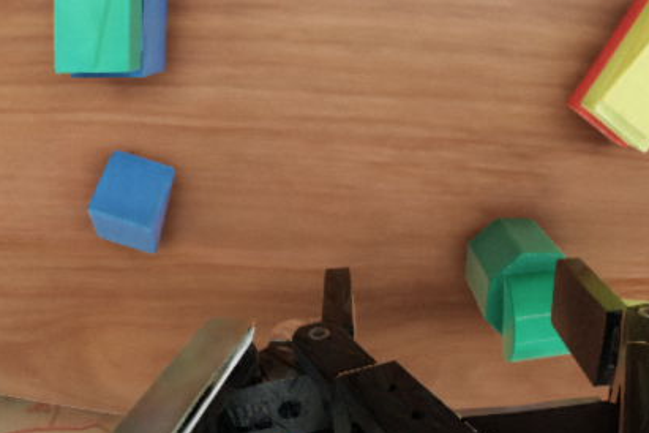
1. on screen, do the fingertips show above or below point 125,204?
below
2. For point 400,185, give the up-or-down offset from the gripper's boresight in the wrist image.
0.012 m up
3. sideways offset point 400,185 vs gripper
0.009 m to the left
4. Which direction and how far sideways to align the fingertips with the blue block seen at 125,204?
0.119 m to the left
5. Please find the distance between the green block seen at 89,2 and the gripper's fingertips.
0.147 m
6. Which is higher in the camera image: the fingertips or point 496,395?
the fingertips
